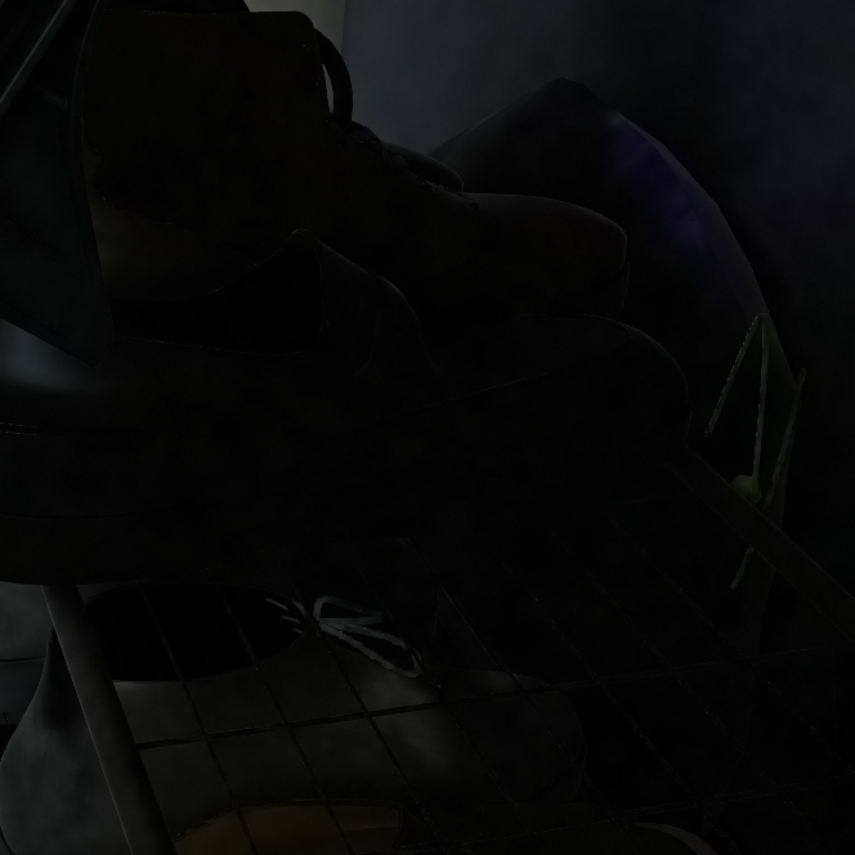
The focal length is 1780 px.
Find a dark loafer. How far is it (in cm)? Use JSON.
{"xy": [244, 410], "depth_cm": 63.1}
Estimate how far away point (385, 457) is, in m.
0.67
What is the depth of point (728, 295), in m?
0.96
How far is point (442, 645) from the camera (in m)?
1.17
